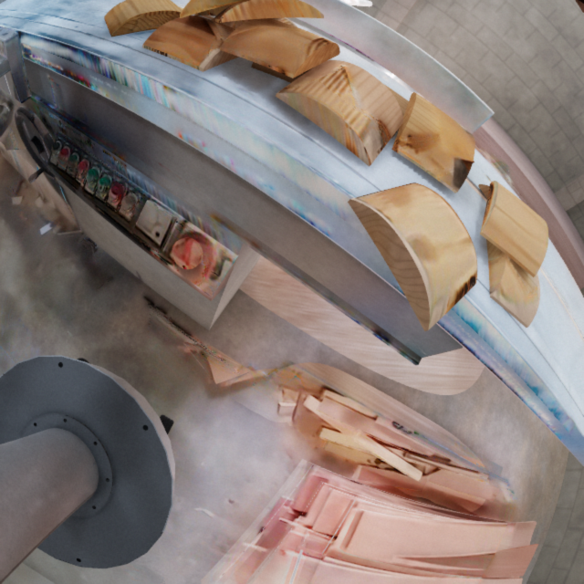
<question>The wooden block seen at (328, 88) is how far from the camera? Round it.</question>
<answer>About 24 cm</answer>
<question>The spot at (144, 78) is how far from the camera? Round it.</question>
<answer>About 22 cm</answer>
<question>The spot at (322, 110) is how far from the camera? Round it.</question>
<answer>About 24 cm</answer>
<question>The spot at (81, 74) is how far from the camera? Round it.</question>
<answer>About 25 cm</answer>
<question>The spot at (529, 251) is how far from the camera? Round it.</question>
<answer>About 26 cm</answer>
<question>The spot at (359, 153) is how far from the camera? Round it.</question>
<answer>About 26 cm</answer>
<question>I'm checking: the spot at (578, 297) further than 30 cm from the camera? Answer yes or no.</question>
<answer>Yes</answer>
